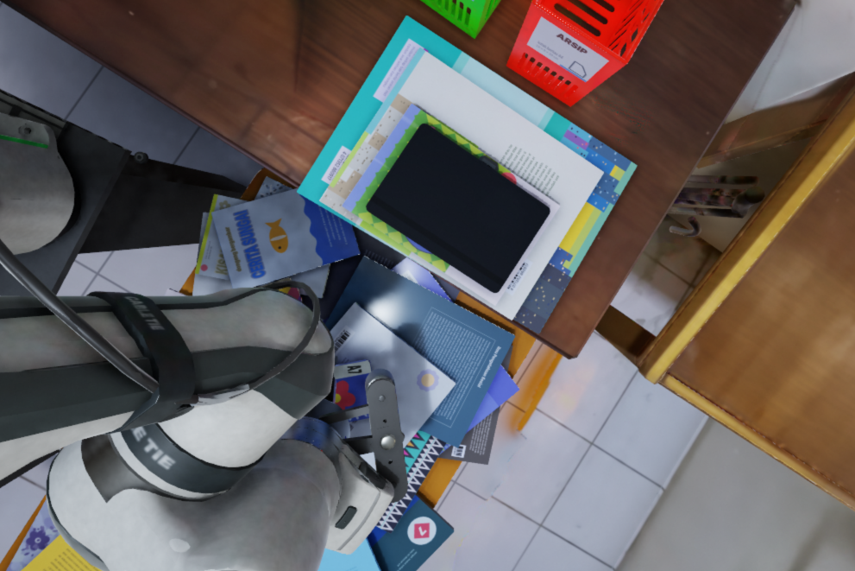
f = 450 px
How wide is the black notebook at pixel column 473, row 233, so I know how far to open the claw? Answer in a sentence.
The black notebook at pixel column 473, row 233 measures 3.9 inches across.
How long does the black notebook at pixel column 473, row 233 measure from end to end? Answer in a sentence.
The estimated length of the black notebook at pixel column 473, row 233 is 5.6 inches.
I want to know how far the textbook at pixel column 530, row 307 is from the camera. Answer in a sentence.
The textbook at pixel column 530, row 307 lies at roughly 17.5 inches from the camera.
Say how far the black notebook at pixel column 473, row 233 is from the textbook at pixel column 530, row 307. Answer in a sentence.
From the black notebook at pixel column 473, row 233 to the textbook at pixel column 530, row 307 it is 4.0 inches.
